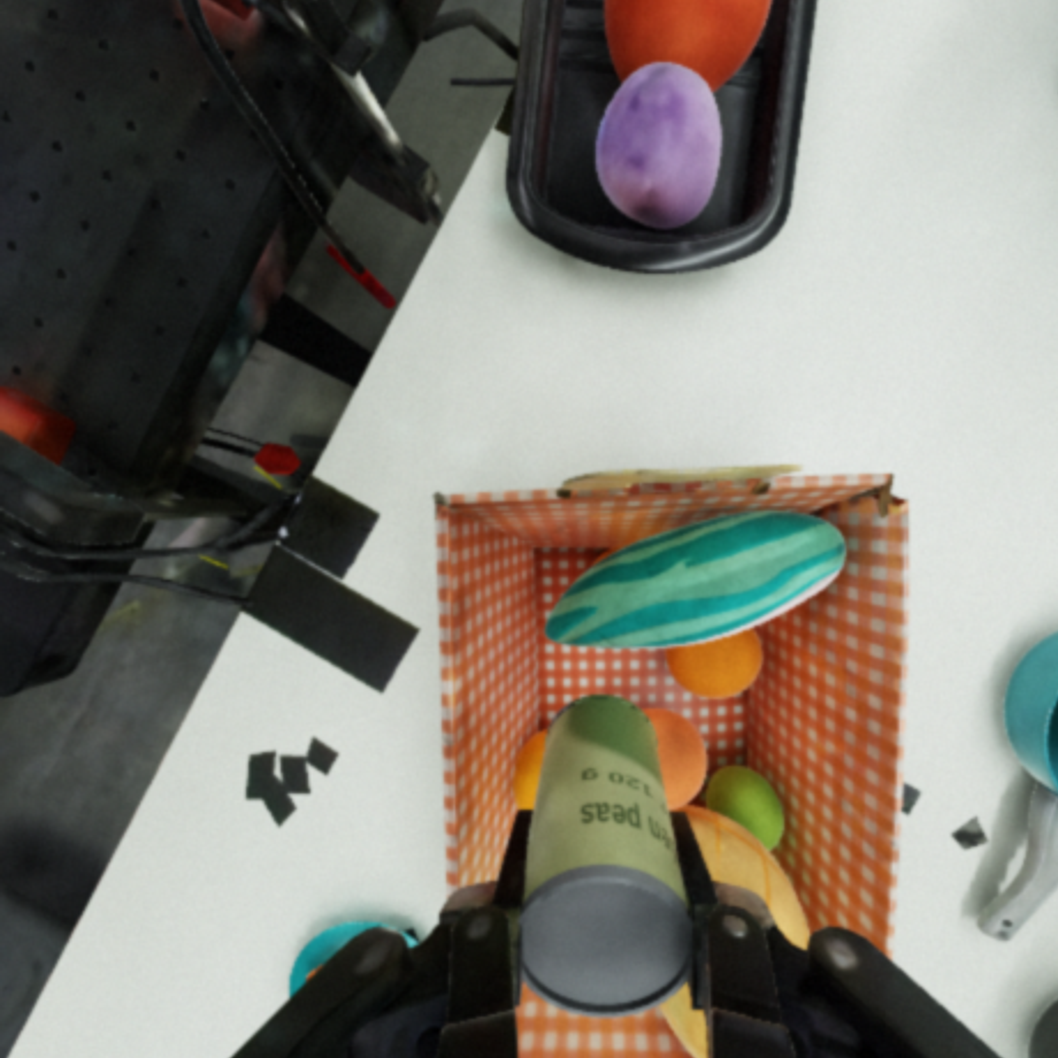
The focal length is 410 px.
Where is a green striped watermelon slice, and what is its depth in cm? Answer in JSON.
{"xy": [668, 583], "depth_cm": 15.2}
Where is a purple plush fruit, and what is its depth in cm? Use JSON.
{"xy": [647, 120], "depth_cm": 18.0}
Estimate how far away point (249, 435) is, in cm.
103.1
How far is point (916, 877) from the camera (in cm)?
26.6
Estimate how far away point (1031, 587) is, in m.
0.256
